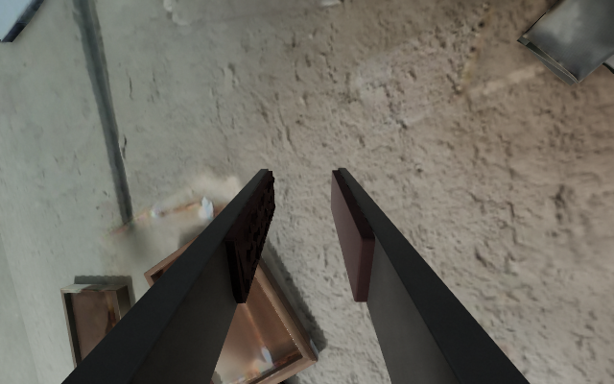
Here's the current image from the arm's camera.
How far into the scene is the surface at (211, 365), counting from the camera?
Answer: 0.037 m
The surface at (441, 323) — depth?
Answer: 0.025 m
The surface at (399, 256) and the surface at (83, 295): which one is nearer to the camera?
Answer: the surface at (399, 256)
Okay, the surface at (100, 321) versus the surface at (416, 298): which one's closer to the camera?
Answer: the surface at (416, 298)
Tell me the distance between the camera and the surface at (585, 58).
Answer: 0.142 m
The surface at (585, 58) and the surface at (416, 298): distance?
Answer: 0.236 m
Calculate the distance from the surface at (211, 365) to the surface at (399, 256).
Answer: 0.039 m
